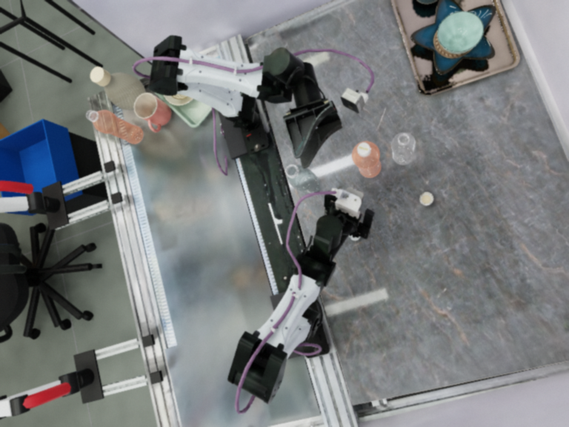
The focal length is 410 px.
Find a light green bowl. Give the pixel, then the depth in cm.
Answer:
[464,37], 111.4 cm

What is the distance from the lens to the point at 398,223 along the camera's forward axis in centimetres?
113.0

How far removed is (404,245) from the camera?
1.12m

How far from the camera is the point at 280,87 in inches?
34.96

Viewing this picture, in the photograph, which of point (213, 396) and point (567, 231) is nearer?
point (567, 231)

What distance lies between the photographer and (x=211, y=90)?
1.02 metres

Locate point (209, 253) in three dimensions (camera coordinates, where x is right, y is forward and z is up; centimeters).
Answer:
(-23.1, 127.2, -12.2)

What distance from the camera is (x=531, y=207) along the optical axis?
3.436ft

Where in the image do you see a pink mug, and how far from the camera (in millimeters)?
(148, 107), 1345 millimeters

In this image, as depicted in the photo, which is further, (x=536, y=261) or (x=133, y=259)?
(x=133, y=259)

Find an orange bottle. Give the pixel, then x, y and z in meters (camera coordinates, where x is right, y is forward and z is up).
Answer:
(121, 127), at (-0.495, 1.263, 0.261)

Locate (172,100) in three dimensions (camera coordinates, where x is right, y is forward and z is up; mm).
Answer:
(-356, 1325, 361)

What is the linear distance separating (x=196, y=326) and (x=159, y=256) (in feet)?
0.83

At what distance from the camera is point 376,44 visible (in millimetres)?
1194

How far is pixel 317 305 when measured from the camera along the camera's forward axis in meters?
1.15

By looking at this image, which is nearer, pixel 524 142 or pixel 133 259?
pixel 524 142

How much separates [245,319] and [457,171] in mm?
724

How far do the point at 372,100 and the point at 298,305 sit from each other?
2.140ft

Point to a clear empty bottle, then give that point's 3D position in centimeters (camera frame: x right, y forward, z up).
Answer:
[401,147], at (28.3, 100.0, 15.8)

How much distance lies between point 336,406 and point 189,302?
523mm

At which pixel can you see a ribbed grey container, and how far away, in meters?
(131, 89), 1.292 meters

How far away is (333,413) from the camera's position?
1130mm
